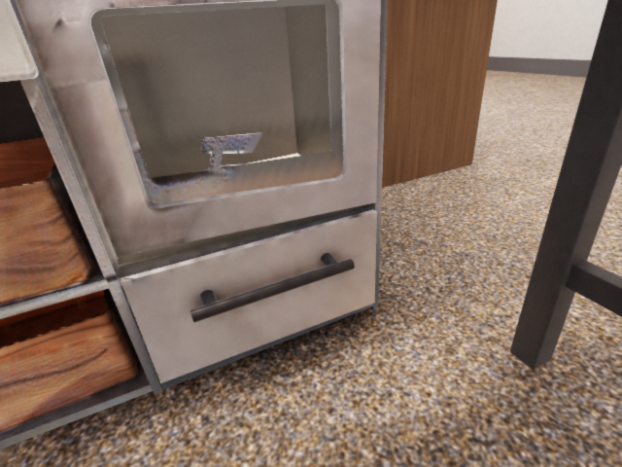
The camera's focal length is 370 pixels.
pixel 445,146 observed depth:
1037 millimetres
the oven drawer near 219,295 camera distance:
434 millimetres
closer to viewer pixel 467,163 vs pixel 203,413:
Pixel 203,413
pixel 9,326 z distance from camera:
567 millimetres
